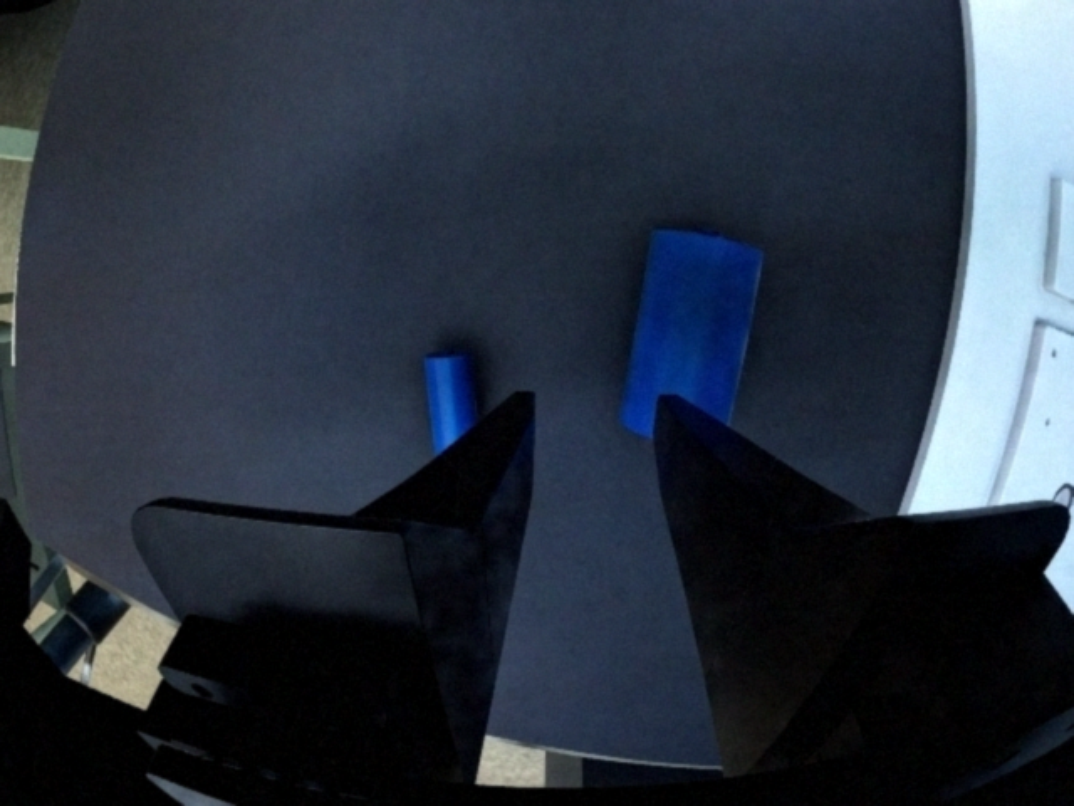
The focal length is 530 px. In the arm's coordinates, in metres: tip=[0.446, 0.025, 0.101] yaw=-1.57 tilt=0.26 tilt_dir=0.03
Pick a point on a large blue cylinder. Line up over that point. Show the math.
Large blue cylinder: at (700, 309)
Where the gripper would land: (581, 364)
Offset right in the image ≈ 0.030 m
Offset up in the image ≈ 0.022 m
Image right, in the arm's axes = (cos(yaw), sin(yaw)) = (cos(-1.57), sin(-1.57)) = (0.001, -1.000)
Image up, in the arm's axes = (-sin(yaw), cos(yaw)) = (1.000, 0.001)
Move = offset right * image right + offset up * image up = 0.030 * (0.001, -1.000) + 0.022 * (1.000, 0.001) = (0.022, -0.030) m
New position = tip + move = (0.446, 0.025) + (0.022, -0.030) = (0.468, -0.005) m
Length of the move = sqrt(0.022^2 + (-0.030)^2) = 0.037 m
Lined up to begin with (within 0.02 m)? 0.037 >= 0.02, so no
